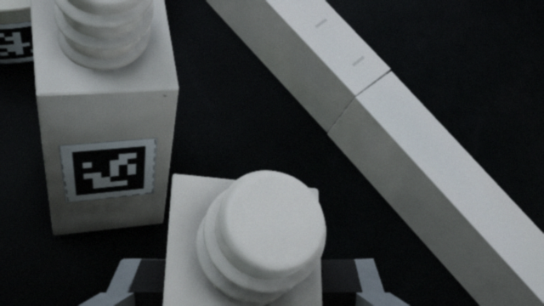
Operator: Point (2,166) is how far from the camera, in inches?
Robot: 7.7
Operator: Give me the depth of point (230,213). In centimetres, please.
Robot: 10.9
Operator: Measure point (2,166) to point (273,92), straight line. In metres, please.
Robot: 0.100
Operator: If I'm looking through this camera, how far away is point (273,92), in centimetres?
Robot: 23.6
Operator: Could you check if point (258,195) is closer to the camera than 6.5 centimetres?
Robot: no
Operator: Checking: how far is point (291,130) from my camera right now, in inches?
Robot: 9.1
